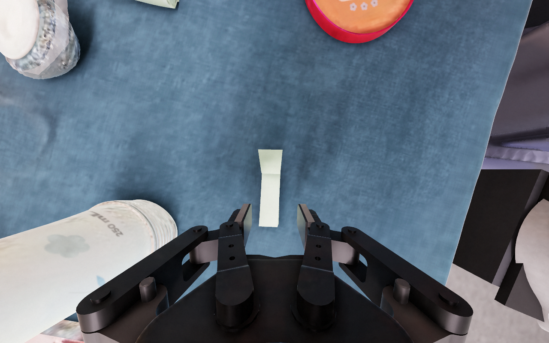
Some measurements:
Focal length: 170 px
Teleop check — nudging the hand 92 millimeters forward, would it still be short of the spot at pixel <36, 74>? No.
Is the gripper going to be short of the spot at pixel <401, 0> even after moving 100 millimeters in the direction it points? No.
What is the fingertip distance to the spot at pixel <541, 324>? My estimate: 321 millimeters.
Quick one: in the hand's frame, is the spot at pixel <401, 0> up or down from the tool line, and how far? 209 millimeters up in the tool frame.
Check whether the spot at pixel <36, 74> lies right of the TCP. No.
